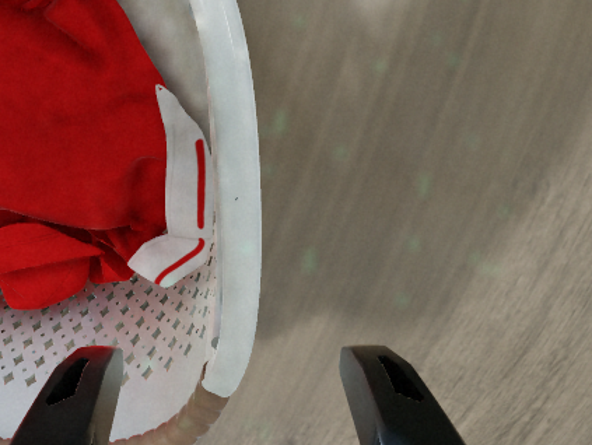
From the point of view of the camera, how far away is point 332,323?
332 mm

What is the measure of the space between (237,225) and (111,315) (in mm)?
160

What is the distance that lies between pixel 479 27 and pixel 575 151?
0.093m

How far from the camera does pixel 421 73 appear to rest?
268 millimetres

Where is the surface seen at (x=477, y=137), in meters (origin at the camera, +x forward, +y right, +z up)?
(0.283, 0.097, 0.043)

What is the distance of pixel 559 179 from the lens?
0.967 ft

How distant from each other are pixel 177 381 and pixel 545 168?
223 millimetres

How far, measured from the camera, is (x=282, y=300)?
12.74 inches

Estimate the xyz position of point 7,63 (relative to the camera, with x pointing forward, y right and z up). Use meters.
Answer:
(0.195, -0.115, 0.063)

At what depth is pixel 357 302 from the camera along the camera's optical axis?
326 millimetres

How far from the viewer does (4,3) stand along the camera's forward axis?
0.672 feet

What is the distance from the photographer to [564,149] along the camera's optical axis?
0.287 meters

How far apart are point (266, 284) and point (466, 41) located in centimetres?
17.2

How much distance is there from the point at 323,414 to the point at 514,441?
0.155 metres

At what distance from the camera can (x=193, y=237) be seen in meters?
0.235

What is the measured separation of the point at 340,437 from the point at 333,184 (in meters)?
0.192

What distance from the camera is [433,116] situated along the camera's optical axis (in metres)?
0.278

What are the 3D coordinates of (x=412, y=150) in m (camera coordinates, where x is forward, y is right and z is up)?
(0.285, 0.061, 0.037)
